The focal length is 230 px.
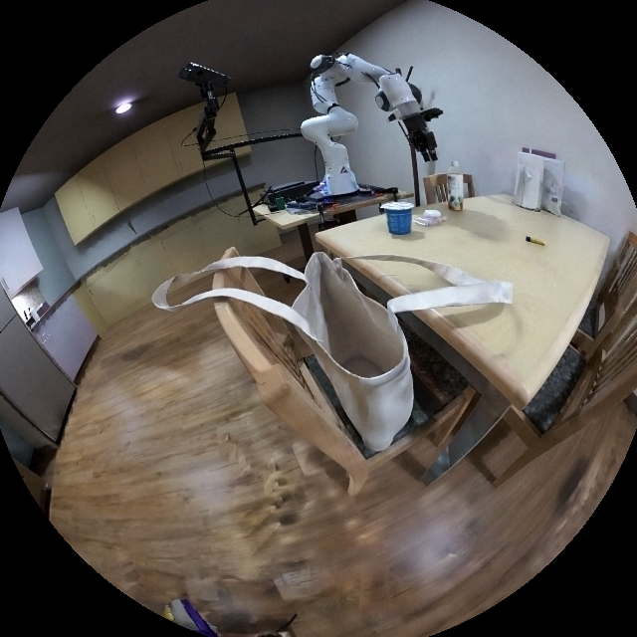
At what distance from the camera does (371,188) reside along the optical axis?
3.545 ft

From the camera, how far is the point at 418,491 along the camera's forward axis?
26.75 inches

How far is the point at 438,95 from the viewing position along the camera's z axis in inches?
36.94

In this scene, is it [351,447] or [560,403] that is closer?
[351,447]

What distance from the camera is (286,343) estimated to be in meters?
0.729

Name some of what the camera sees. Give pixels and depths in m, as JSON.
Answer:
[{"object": "clear plastic bottle", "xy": [455, 193], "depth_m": 0.703}, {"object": "white tote bag", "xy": [359, 331], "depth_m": 0.658}]

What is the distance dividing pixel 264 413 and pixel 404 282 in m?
1.011

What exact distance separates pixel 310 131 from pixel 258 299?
911 millimetres

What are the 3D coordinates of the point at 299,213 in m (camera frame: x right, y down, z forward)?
(-0.087, -0.470, 0.965)

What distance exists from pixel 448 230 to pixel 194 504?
1540 mm

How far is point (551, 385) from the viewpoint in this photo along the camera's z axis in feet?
1.437

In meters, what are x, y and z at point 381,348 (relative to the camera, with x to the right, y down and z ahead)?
(0.163, 0.078, 0.581)

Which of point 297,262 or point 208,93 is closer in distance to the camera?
point 208,93

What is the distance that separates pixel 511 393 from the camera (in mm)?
221

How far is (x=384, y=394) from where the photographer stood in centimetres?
32.1

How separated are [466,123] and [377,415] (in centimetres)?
180.0

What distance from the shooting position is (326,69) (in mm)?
578
